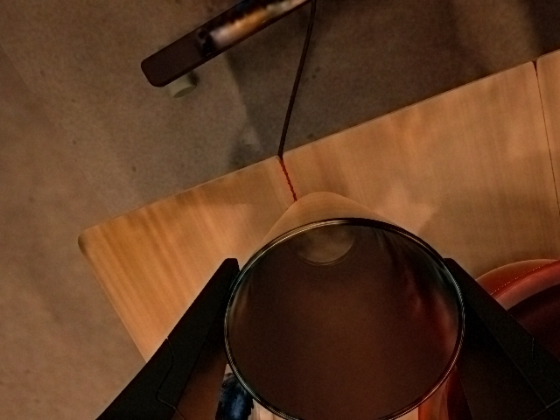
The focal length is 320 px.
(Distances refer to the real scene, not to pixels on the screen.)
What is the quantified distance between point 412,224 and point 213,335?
146mm

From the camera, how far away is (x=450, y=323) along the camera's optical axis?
0.10 meters

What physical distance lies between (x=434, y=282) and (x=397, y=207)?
92 millimetres

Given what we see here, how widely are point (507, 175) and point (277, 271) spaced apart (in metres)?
0.15

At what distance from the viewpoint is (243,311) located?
0.380ft

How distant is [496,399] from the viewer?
0.273 ft

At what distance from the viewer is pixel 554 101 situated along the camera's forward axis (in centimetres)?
16.9

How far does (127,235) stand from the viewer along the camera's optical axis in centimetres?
20.8

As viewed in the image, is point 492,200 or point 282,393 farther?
point 492,200

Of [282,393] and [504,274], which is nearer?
[282,393]

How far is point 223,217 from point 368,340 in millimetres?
110

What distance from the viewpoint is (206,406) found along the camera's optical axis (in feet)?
0.30

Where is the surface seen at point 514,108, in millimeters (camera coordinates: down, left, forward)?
(-57, -132, 172)

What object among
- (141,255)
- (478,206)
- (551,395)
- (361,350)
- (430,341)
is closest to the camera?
(551,395)

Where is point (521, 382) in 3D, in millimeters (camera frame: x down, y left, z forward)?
(42, -58, 73)

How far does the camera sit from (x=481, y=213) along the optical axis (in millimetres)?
189

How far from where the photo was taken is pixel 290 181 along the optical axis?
0.19 metres
